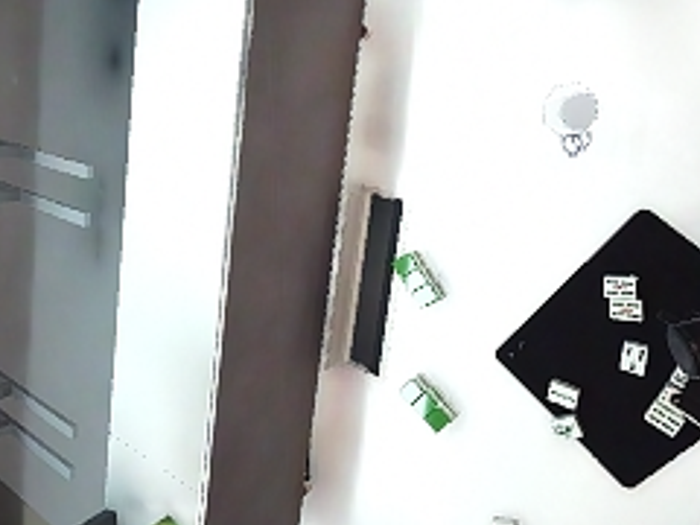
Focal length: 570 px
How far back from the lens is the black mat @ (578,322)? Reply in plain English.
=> Close to 98.4 cm.
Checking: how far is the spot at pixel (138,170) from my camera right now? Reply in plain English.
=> About 148.6 cm.
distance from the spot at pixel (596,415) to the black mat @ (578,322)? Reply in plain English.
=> Looks like 15.4 cm.
